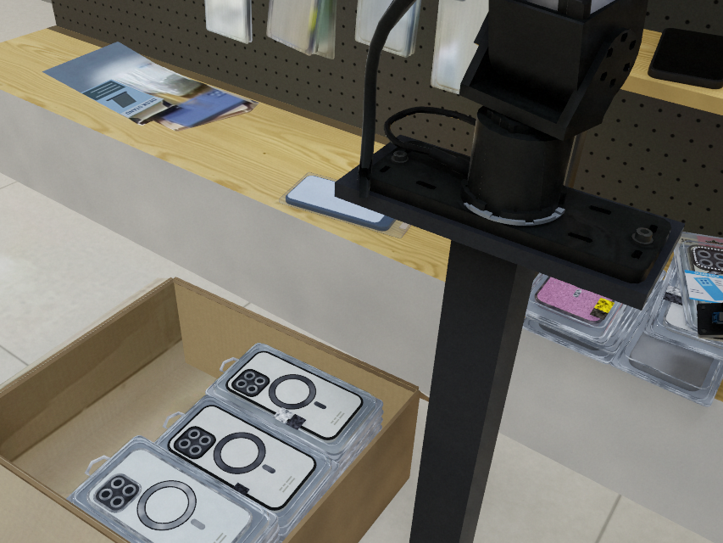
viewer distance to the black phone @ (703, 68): 75.6 cm
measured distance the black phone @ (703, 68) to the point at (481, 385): 42.7 cm
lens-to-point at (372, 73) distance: 49.8 cm
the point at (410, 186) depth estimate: 51.0 cm
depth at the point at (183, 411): 98.4 cm
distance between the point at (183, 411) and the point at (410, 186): 60.1 cm
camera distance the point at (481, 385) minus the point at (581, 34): 18.5 cm
